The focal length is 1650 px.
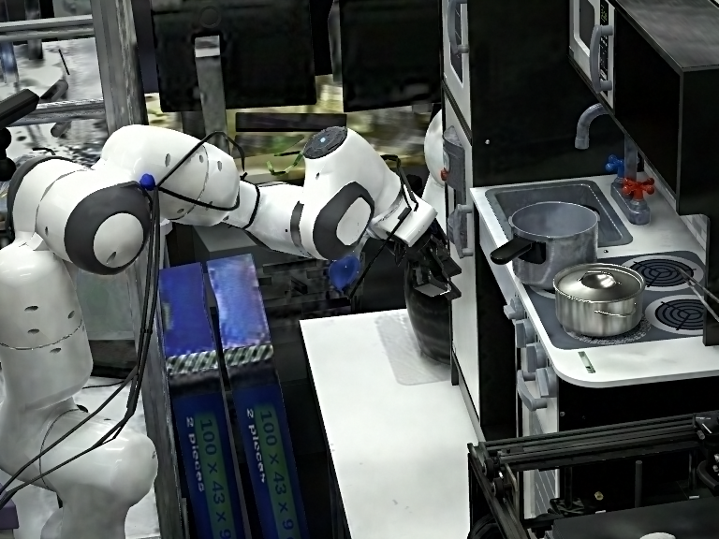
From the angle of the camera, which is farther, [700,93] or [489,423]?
[489,423]

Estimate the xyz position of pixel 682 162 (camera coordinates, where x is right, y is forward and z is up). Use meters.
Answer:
(0.389, 1.994, 0.129)

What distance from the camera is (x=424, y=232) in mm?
2368

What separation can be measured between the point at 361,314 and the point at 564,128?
0.922m

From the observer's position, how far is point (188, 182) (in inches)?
80.59

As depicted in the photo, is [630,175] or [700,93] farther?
[630,175]

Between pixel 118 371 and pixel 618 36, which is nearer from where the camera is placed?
pixel 618 36

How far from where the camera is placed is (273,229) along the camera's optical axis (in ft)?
7.514

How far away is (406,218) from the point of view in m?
2.302

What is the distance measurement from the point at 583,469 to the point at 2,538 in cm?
119.9

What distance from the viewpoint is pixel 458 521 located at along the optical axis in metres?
2.706

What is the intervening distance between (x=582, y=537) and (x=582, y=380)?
23.0 cm

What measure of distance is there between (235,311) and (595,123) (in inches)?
33.75

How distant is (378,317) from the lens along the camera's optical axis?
11.147 ft

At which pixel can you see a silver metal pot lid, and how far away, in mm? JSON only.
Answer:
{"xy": [631, 282], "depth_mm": 2168}

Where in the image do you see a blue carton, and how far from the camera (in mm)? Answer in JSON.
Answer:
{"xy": [195, 427], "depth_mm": 2985}

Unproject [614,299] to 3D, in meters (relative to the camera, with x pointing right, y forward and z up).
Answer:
(0.326, 2.112, -0.039)

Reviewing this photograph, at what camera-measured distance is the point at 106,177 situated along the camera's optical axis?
6.545 ft

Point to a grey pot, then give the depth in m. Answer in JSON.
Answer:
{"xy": [566, 231], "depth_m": 2.351}

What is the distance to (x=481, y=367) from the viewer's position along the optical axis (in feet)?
9.091
